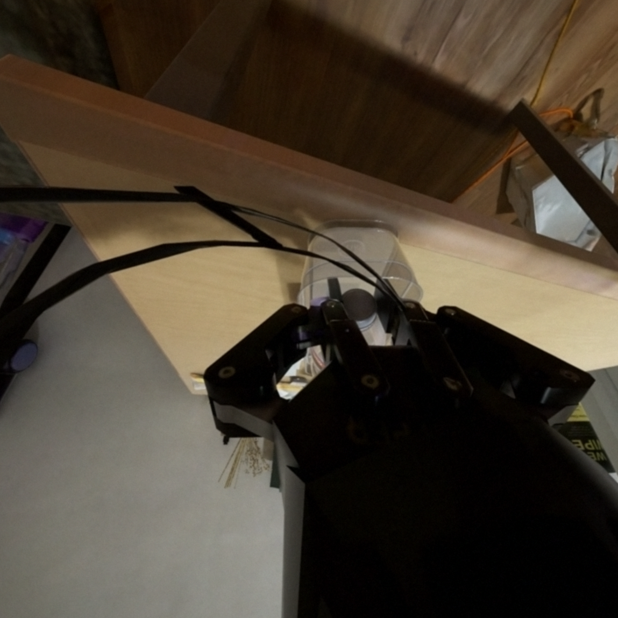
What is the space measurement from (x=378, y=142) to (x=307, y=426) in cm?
99.2

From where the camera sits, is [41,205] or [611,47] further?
[611,47]

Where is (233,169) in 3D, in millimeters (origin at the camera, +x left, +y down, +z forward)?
(43, -82, 139)

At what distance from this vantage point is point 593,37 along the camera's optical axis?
553mm

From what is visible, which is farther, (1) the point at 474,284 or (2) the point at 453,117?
(2) the point at 453,117

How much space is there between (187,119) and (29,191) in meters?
0.11

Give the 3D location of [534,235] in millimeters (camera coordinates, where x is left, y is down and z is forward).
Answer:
(-204, -67, 204)

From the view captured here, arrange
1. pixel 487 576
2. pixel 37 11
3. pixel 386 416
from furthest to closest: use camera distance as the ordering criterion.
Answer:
pixel 37 11, pixel 386 416, pixel 487 576

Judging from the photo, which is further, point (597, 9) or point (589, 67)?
point (589, 67)

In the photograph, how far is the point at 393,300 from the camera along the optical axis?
0.12m

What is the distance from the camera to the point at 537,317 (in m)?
0.29

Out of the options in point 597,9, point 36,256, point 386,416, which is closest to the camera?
point 386,416

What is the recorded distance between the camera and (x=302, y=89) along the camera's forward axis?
68.5 centimetres

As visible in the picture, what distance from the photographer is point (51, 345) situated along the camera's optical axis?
33.27 inches

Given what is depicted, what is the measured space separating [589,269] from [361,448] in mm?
304

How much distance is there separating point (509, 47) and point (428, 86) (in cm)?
19.8

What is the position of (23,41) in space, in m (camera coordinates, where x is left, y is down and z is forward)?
(0.342, -0.325, 0.293)

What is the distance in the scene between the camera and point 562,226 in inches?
30.95

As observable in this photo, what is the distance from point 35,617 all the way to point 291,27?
1.53 m

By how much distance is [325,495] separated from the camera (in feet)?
0.15

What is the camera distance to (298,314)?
0.12m

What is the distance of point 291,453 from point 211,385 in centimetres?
3.4

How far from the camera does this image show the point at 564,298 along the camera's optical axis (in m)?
0.25
